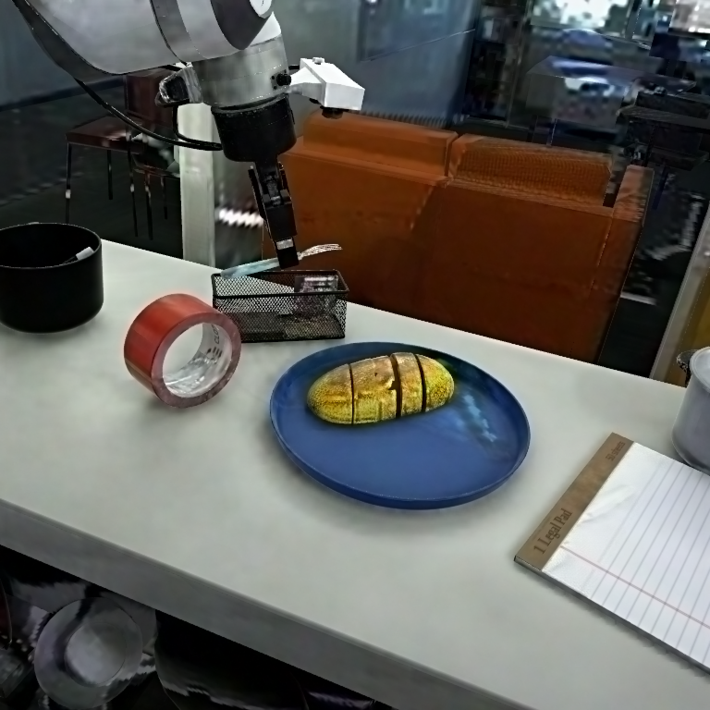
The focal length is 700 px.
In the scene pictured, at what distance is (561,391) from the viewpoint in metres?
0.755

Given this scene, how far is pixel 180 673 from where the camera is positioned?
2.277 ft

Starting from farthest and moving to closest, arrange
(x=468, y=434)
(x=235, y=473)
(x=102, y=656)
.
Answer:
(x=102, y=656)
(x=468, y=434)
(x=235, y=473)

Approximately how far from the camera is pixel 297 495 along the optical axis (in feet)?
1.906

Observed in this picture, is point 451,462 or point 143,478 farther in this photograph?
point 451,462

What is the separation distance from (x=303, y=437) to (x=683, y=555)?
331mm

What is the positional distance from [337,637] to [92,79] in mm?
475

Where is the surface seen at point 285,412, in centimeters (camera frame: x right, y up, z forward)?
(-6.7, -5.6, 67.0)

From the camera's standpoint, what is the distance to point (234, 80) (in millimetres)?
622

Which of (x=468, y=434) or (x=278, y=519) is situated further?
(x=468, y=434)

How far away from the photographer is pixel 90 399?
2.191 ft

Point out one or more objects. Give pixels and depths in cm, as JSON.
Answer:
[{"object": "blue plate", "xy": [410, 465], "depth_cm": 62.0}, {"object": "black wire mesh holder", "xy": [344, 291], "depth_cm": 77.7}, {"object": "yellow bread-like food", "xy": [345, 391], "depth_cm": 66.3}, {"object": "red tape roll", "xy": [142, 348], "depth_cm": 62.2}]

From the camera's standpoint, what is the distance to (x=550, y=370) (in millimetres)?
791

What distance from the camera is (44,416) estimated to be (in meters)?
0.640

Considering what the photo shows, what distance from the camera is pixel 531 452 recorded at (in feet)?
2.159

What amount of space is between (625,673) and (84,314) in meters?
0.617

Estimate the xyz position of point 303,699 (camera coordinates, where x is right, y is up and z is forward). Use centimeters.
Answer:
(-4.9, -33.0, 66.7)

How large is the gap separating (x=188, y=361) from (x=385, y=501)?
0.293m
